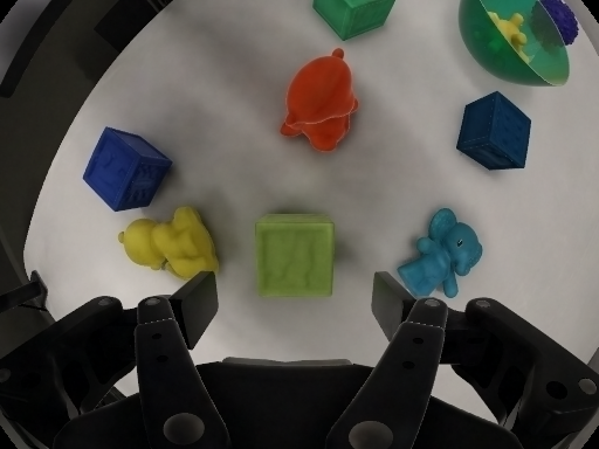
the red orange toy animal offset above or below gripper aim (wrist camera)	Up by 10.8 cm.
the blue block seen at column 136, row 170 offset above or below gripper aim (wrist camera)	Up by 6.7 cm.
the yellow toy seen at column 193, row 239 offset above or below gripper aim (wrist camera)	Up by 0.9 cm.
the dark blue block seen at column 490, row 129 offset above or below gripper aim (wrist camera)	Up by 10.5 cm.
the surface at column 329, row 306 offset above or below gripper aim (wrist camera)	Down by 6.5 cm.
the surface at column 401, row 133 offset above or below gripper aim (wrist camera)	Up by 10.2 cm.
